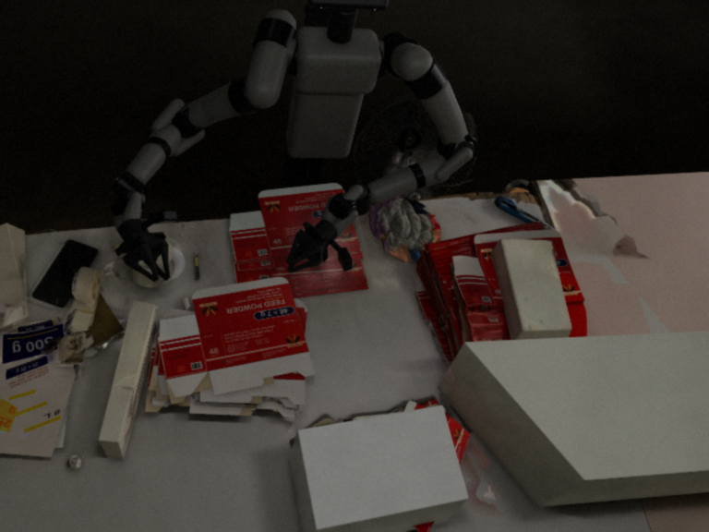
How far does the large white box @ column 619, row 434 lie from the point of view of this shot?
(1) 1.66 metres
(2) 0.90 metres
1
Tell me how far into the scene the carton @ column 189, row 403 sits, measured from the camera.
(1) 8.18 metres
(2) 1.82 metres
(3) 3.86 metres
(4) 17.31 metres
2
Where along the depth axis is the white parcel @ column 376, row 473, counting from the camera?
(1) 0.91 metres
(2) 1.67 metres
2
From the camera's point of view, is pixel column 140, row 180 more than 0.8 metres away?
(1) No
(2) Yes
2
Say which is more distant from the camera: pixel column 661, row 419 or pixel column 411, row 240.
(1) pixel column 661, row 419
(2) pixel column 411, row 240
2
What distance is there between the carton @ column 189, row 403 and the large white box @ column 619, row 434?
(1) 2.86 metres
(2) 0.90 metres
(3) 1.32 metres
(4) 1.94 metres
2
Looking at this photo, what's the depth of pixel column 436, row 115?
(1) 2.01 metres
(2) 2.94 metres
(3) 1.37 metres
1
